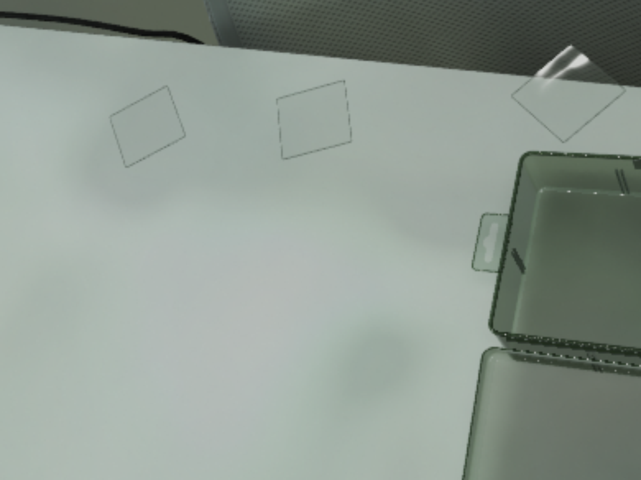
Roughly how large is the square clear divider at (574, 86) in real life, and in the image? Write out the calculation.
Actual span ≈ 5.1 cm
Endpoints: (536, 119), (598, 67)
Span in pixels = √((598 - 536)² + (119 - 67)²) = 81 px
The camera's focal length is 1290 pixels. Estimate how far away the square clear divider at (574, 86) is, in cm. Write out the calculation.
Distance = focal length × actual span / span in pixels = 1290 × 5.1 / 81 = 81.2 cm
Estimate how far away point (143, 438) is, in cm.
83.4
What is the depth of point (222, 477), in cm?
79.8
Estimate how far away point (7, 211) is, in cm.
97.2
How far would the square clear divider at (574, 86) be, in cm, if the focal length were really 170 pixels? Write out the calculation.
Distance = focal length × actual span / span in pixels = 170 × 5.1 / 81 = 10.7 cm
